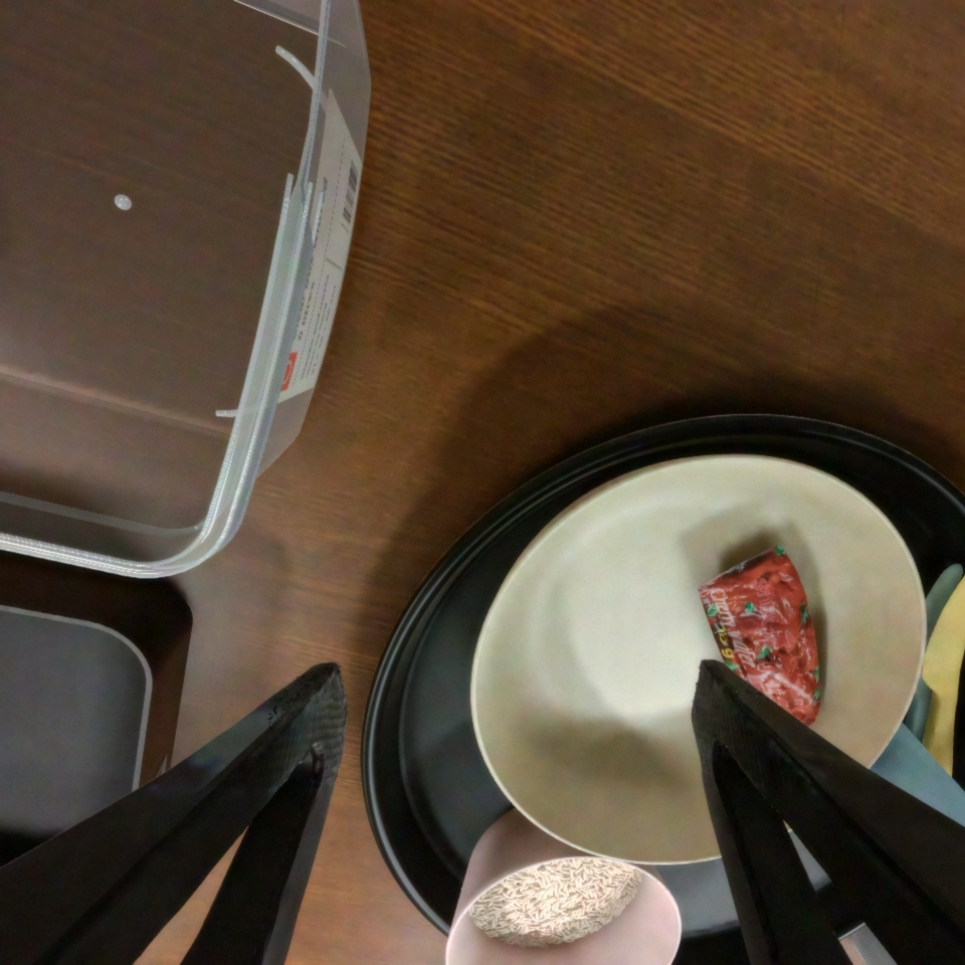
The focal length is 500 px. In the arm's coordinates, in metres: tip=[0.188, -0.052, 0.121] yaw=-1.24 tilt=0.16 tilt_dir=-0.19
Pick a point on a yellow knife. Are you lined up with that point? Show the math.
Yellow knife: at (941, 709)
Where the gripper would land: (495, 482)
Error right in the image: about 0.246 m
Error up in the image: about -0.132 m
Image right, in the arm's axes = (cos(yaw), sin(yaw)) = (cos(-1.24), sin(-1.24)) = (0.325, -0.946)
Image up, in the arm's axes = (-sin(yaw), cos(yaw)) = (0.946, 0.325)
Move = error right * image right + error up * image up = 0.246 * (0.325, -0.946) + (-0.132) * (0.946, 0.325) = (-0.045, -0.276) m
Goal = tip + move = (0.188, -0.052) + (-0.045, -0.276) = (0.143, -0.328) m
Length of the move = sqrt((-0.045)^2 + (-0.276)^2) = 0.280 m
Lined up (within 0.02 m)? 0.280 >= 0.02, so no
